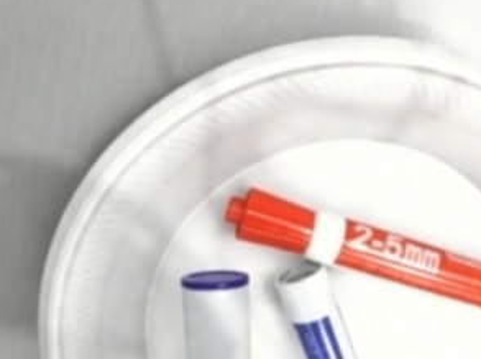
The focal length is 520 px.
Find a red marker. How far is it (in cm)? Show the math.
Location: (442, 271)
Edges: (414, 290), (428, 244)
Span in the image = √((428 − 414)² + (290 − 244)²) = 48 px
True span ≈ 1.7 cm
Depth = focal length × true span ÷ span in the image = 520 × 1.7 ÷ 48 = 18.4 cm
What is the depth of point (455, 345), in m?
0.20
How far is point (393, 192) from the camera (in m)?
0.18
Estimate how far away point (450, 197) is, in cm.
17.9
